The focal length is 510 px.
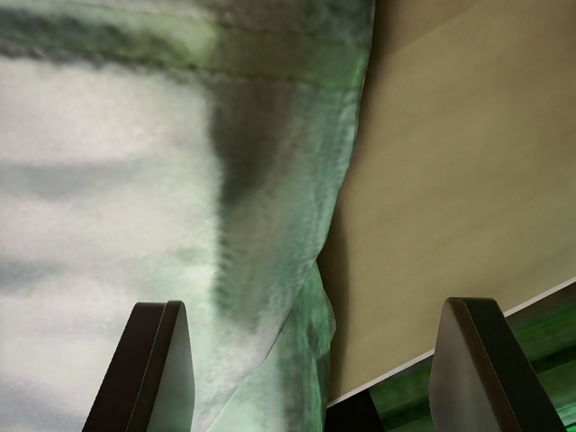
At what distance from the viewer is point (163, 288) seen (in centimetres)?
8.8

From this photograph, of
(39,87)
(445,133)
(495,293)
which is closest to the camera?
(39,87)

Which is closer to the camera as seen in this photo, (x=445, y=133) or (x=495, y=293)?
(x=445, y=133)

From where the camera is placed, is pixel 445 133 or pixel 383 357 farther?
pixel 383 357

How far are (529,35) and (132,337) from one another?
0.256 feet

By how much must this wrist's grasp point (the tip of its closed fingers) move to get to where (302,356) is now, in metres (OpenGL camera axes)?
(-0.001, -0.008, -0.023)

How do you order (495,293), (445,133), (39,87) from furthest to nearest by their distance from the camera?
(495,293) > (445,133) > (39,87)

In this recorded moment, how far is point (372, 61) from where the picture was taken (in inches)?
3.27

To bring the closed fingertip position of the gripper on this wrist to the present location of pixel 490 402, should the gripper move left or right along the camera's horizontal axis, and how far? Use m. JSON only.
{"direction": "right", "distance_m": 0.018}

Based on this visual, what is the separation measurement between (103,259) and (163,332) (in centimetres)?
2.4

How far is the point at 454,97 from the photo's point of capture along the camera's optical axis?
8.9 cm

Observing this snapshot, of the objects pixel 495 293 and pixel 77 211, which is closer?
pixel 77 211

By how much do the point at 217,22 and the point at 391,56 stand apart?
1.18 inches

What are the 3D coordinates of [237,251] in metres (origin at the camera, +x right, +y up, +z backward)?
(-0.009, -0.006, -0.087)

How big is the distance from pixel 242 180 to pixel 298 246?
0.02 meters

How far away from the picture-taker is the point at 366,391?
0.21 meters

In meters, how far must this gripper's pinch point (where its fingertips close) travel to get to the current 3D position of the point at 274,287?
0.02

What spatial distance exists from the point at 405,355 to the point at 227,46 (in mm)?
80

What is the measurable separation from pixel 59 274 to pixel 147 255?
0.047ft

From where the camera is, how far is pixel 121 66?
0.226 feet

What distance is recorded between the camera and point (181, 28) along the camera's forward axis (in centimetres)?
6.8

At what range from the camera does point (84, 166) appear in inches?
2.95

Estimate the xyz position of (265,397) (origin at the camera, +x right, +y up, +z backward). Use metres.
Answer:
(-0.005, -0.037, -0.105)

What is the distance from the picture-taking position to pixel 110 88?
7.0cm

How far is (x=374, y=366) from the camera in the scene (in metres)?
0.12

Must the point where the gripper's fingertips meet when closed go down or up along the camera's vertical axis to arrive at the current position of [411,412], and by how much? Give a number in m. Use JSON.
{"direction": "down", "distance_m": 0.062}

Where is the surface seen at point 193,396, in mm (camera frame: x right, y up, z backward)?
(-15, -28, -80)
